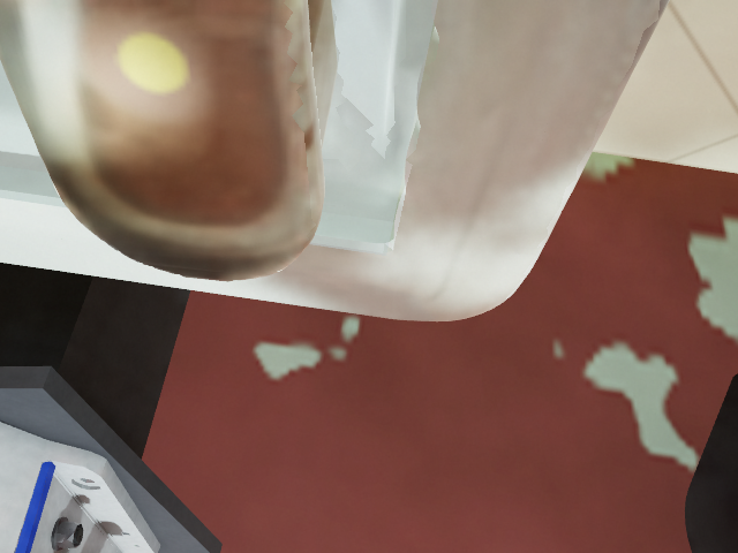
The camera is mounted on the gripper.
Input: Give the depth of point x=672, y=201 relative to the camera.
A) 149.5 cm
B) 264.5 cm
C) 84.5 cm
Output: A
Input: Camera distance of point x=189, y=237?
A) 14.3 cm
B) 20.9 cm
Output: B
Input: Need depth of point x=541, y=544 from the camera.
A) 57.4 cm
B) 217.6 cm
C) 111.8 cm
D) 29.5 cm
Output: C
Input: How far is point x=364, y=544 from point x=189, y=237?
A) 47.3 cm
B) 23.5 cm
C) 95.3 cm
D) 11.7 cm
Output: C
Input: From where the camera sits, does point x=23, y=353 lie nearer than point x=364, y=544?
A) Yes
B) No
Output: A
